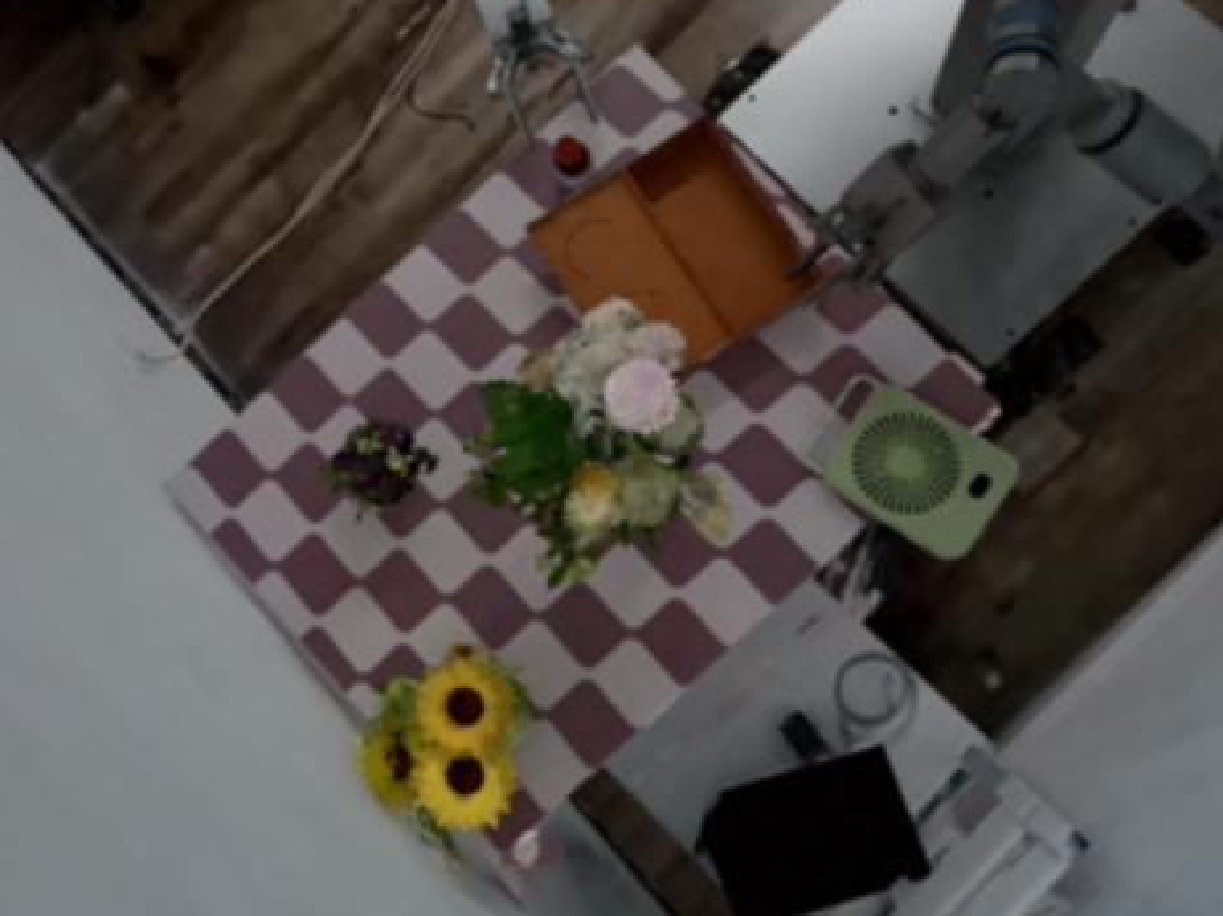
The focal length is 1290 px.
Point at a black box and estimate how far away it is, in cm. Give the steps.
Pixel: (798, 837)
Edge pixels: (714, 867), (907, 809)
Span in the image = √((907 − 714)² + (867 − 809)²) = 202 px
Real span ≈ 25.4 cm
Distance = focal length × real span ÷ span in the image = 1290 × 25.4 ÷ 202 = 162.2 cm
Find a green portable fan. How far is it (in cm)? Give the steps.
Pixel: (930, 472)
Edge pixels: (828, 412), (989, 516)
Span in the image = √((989 − 828)² + (516 − 412)²) = 192 px
Real span ≈ 20.1 cm
Distance = focal length × real span ÷ span in the image = 1290 × 20.1 ÷ 192 = 135.0 cm
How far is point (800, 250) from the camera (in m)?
1.496
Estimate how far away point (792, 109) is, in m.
2.006
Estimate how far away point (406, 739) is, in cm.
144.1
